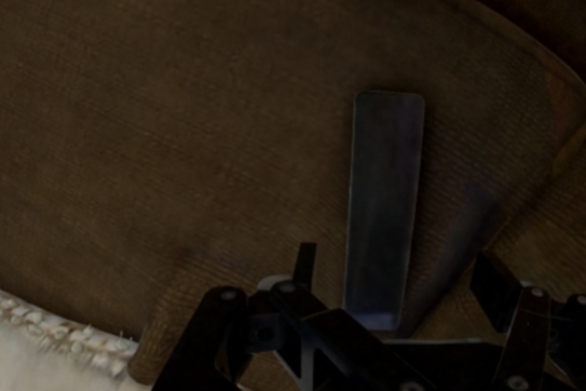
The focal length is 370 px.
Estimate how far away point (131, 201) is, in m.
0.23
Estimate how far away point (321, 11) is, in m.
0.18
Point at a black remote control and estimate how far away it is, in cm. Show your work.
Position in the image: (377, 140)
Edges: (348, 208), (414, 212)
Apparent span = sqrt((414 - 348)^2 + (212 - 208)^2) = 66 px
True span: about 3.7 cm
Depth = focal length * true span / apparent span = 370 * 3.7 / 66 = 20.7 cm
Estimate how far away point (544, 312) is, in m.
0.10
